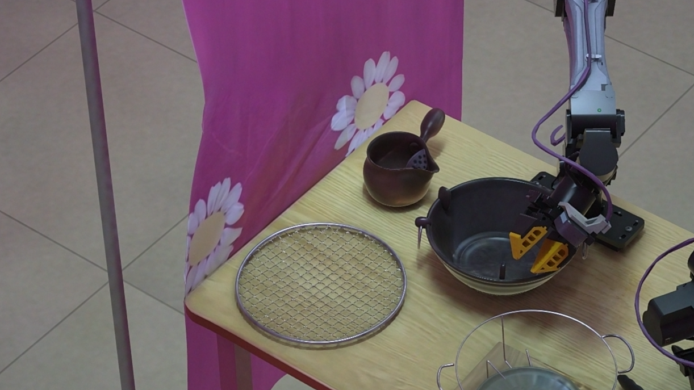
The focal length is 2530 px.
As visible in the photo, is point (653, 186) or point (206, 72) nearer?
point (206, 72)

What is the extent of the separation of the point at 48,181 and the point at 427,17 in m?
1.318

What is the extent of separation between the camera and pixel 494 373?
3.725 meters

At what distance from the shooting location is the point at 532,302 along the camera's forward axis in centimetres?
386.8

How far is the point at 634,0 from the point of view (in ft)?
18.372

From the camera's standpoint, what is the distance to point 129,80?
5431 millimetres

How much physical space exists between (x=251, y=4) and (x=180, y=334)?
1.317 m

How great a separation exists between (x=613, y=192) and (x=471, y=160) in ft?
3.557

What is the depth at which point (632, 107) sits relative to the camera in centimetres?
533.2

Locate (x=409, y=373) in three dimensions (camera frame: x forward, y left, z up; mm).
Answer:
(3763, -92, -266)

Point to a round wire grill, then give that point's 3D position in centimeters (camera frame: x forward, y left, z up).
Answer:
(273, 333), at (381.1, 11.1, -20.9)

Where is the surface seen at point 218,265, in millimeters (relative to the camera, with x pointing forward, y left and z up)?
(3940, 199, -111)

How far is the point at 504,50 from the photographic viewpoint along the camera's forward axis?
17.982ft

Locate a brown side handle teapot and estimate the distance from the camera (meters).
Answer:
[405,162], 4.078 meters

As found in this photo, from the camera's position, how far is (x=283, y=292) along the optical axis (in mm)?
3895

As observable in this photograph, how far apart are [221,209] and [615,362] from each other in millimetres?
673

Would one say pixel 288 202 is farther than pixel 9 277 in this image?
No

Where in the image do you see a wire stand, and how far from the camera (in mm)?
[631,352], 3604 mm

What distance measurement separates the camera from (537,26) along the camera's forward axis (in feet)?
18.173

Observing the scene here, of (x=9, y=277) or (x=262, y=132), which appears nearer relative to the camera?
(x=262, y=132)
